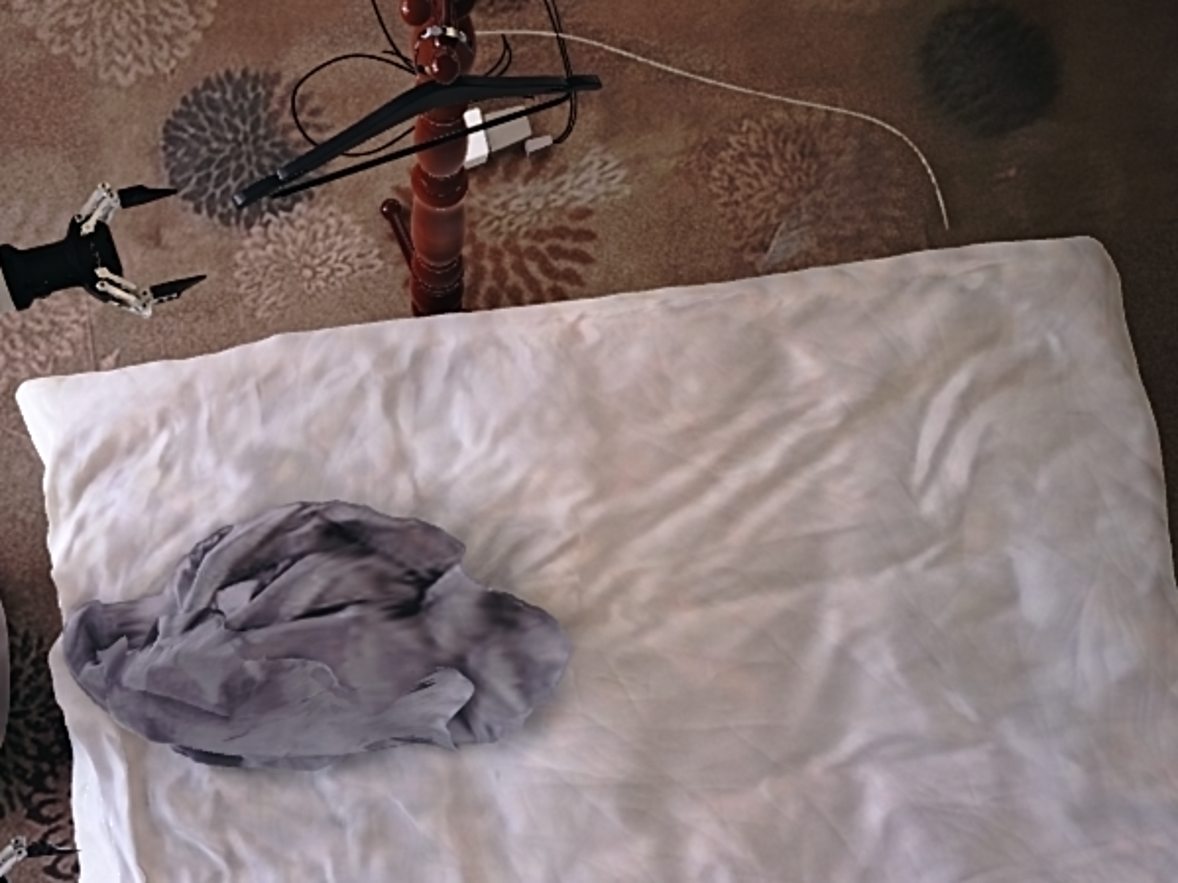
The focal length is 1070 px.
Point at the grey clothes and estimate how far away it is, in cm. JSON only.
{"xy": [406, 626], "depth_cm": 155.3}
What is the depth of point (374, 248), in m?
2.367
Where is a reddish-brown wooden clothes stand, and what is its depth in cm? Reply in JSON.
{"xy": [431, 260], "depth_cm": 178.3}
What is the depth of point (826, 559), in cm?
173.1
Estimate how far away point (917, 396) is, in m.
1.804
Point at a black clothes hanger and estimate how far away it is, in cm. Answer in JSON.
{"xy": [410, 109], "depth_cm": 109.2}
